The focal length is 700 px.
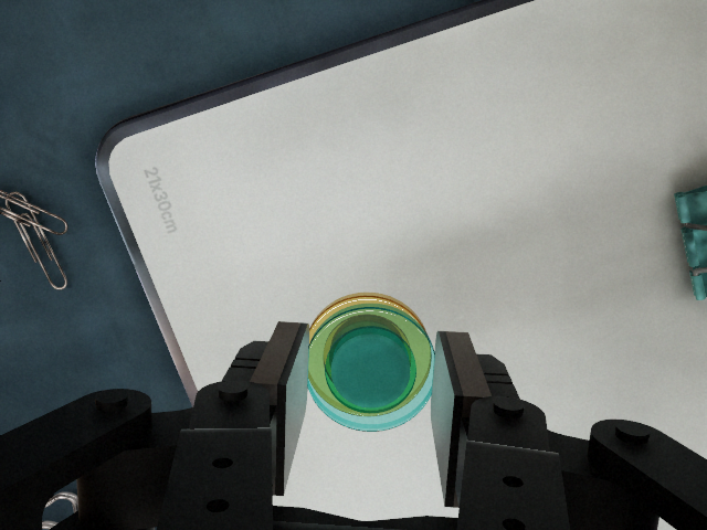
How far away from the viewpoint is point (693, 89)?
19.2cm

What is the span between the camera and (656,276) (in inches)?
8.17

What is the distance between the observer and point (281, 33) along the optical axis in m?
0.198

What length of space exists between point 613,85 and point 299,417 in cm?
12.4

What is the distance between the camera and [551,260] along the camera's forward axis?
20.7 cm

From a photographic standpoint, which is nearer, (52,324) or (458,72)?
(458,72)

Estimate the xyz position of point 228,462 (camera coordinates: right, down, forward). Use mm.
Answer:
(-16, 24, 87)

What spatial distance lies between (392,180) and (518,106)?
0.041 meters

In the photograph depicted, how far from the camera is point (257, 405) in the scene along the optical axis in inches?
4.42

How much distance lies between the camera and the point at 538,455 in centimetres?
9.1

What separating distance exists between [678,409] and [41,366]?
0.206 metres

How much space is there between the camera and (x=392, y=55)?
193mm

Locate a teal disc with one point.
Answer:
[366,377]

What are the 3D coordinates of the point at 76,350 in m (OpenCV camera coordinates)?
(-0.091, 0.028, 0.229)

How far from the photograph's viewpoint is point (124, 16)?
19.9 cm

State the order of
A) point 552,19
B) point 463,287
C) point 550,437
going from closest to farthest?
point 550,437 < point 552,19 < point 463,287

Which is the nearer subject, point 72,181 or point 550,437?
point 550,437

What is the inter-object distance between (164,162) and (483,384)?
122 mm
